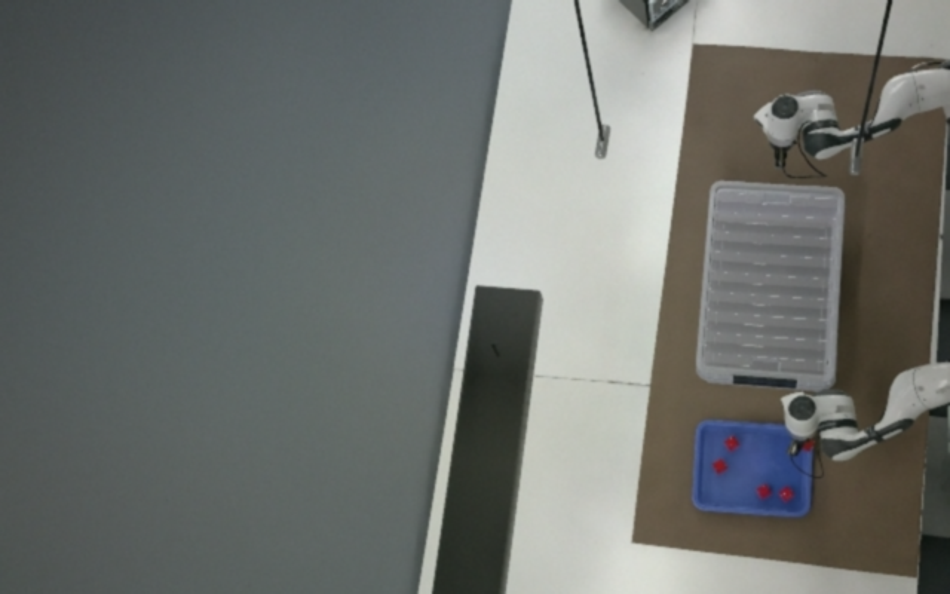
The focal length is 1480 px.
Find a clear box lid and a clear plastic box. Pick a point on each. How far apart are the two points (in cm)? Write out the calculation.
Clear box lid: at (788, 300), depth ~ 426.9 cm
Clear plastic box: at (781, 383), depth ~ 419.0 cm
Offset across the image ~ 23.8 cm
Depth offset = 426.9 - 419.0 = 7.9 cm
Distance = sqrt(offset across the image**2 + depth offset**2) = sqrt(23.8**2 + 7.9**2) = 25.1 cm
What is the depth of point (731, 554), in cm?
425.2
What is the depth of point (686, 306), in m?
4.484
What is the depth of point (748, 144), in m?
4.610
